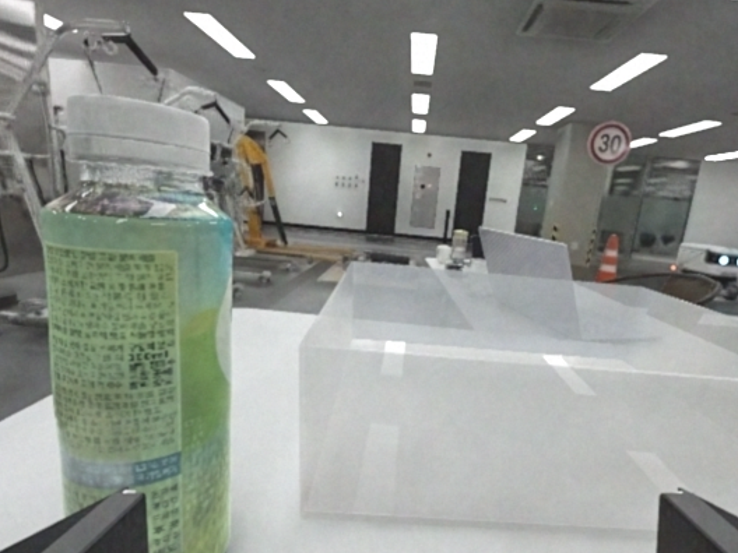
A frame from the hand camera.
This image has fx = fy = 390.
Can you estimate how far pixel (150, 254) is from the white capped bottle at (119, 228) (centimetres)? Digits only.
1.0

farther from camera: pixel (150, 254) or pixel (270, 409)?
pixel (270, 409)

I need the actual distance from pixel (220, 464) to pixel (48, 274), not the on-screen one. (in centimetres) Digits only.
8.9

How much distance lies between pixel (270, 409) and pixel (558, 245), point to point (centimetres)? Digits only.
67.5

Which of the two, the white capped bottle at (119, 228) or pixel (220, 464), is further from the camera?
pixel (220, 464)

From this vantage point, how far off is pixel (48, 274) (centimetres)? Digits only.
13.0

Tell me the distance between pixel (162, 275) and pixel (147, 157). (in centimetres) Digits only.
3.6

